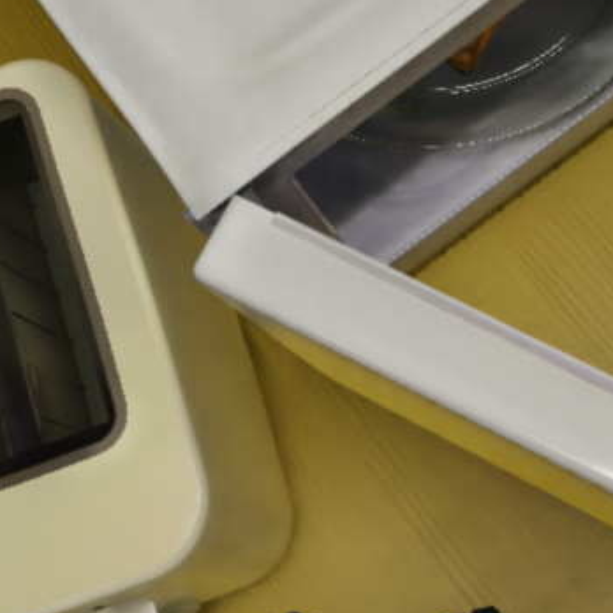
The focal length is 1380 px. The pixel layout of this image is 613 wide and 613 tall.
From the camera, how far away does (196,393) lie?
0.562 metres

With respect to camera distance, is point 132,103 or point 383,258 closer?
point 132,103

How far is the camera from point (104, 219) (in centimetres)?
55.7

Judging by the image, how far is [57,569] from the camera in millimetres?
533

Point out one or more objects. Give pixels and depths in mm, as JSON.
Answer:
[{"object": "cream toaster", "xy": [34, 339], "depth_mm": 583}]

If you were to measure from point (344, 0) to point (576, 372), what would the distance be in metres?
0.145

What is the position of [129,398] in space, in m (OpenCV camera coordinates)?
(-0.068, 0.035, 0.539)

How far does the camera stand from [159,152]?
458 millimetres

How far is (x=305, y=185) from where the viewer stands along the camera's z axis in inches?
26.01

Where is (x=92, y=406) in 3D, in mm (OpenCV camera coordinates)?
(-94, 43, 619)

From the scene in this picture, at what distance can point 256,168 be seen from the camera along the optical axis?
0.449 meters

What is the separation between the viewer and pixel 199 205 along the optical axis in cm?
45.1

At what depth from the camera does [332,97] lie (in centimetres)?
44.8

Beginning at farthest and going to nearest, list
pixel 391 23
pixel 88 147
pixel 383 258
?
pixel 383 258
pixel 88 147
pixel 391 23

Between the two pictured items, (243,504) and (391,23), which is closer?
(391,23)

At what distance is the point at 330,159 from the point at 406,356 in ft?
0.822

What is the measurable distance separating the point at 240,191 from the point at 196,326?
0.159 meters

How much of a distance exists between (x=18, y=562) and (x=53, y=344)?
0.346 feet
